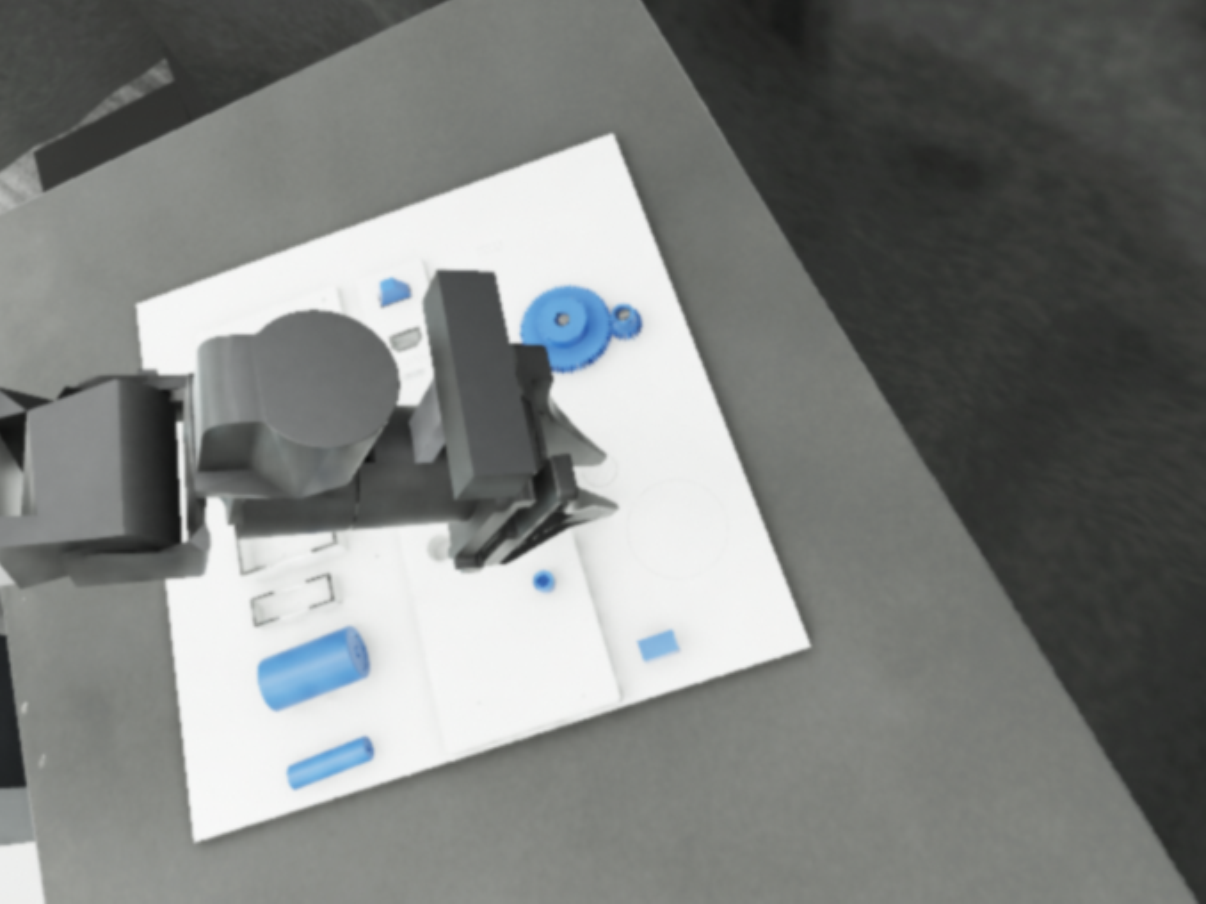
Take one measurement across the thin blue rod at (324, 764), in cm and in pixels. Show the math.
Actual size ≈ 5.2 cm
Edges: (288, 779), (373, 746)
Apparent size = sqrt((373 - 288)^2 + (779 - 746)^2) = 91 px
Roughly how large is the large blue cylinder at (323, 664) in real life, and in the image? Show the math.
Actual size ≈ 6.5 cm
Edges: (260, 689), (366, 648)
Apparent size = sqrt((366 - 260)^2 + (689 - 648)^2) = 114 px
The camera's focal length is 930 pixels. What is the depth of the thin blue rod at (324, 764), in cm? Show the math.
Distance = focal length * actual size / apparent size = 930 * 5.2 / 91 = 53.1 cm
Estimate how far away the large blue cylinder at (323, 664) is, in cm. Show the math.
Distance = focal length * actual size / apparent size = 930 * 6.5 / 114 = 53.0 cm
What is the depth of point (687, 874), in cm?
50.5
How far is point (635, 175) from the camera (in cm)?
67.3
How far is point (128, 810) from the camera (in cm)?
57.4
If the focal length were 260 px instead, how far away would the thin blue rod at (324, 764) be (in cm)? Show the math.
Distance = focal length * actual size / apparent size = 260 * 5.2 / 91 = 14.9 cm
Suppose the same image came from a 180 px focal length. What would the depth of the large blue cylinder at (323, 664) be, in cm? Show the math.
Distance = focal length * actual size / apparent size = 180 * 6.5 / 114 = 10.3 cm
